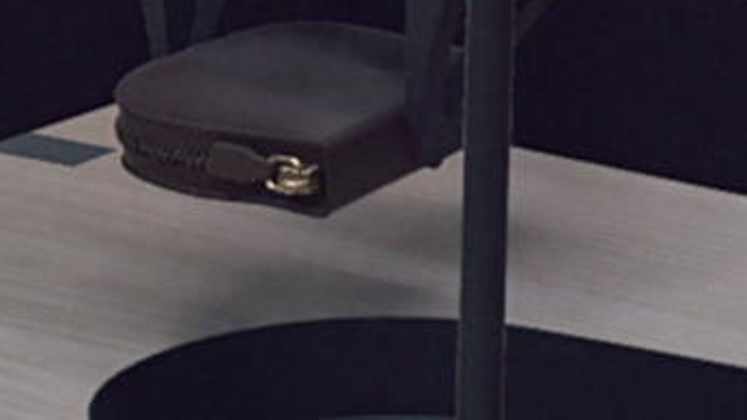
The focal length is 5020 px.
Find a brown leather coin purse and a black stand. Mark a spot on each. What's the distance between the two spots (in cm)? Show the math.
Brown leather coin purse: at (296, 136), depth: about 140.0 cm
Black stand: at (416, 360), depth: about 137.9 cm
Gap across the image: about 6.9 cm
Depth gap = 140.0 - 137.9 = 2.1 cm
Straight-line distance = sqrt(gap across the image^2 + depth gap^2) = sqrt(6.9^2 + 2.1^2) = 7.2 cm
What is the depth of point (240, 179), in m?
1.40
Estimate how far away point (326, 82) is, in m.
1.44
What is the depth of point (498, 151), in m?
1.19
